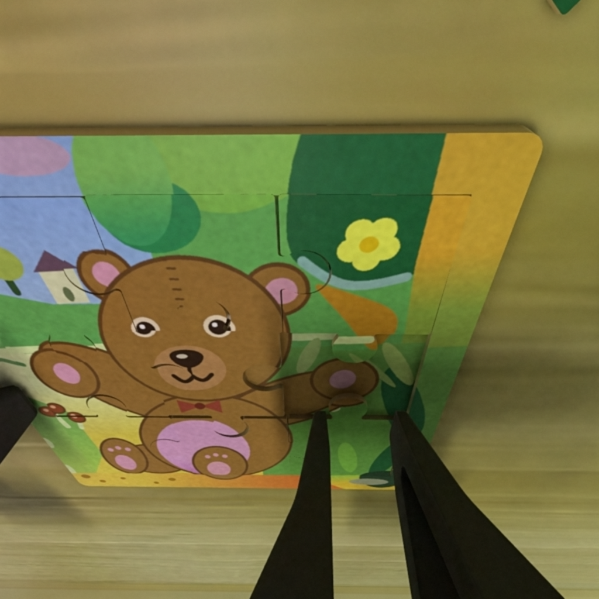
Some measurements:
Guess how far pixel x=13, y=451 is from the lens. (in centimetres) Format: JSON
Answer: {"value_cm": 16.7}
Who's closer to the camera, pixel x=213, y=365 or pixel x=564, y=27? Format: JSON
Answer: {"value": "pixel x=564, y=27"}
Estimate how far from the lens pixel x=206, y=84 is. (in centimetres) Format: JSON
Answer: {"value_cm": 7.5}
